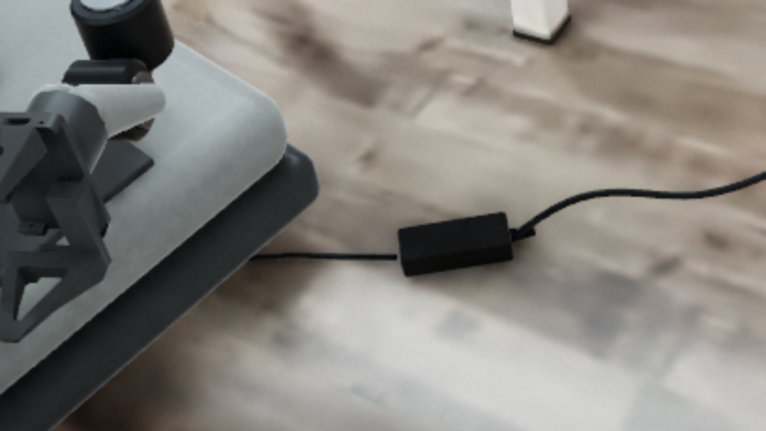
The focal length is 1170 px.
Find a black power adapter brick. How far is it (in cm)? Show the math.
Position in the image: (416, 248)
Opposite edges: (398, 253), (535, 231)
Span in pixels = √((535 - 398)² + (253 - 231)²) = 139 px
Actual span ≈ 13.8 cm
Depth = focal length · actual span / span in pixels = 1170 · 13.8 / 139 = 116.2 cm
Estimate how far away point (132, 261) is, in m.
1.049
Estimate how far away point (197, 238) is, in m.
1.115
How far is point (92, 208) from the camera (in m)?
0.749
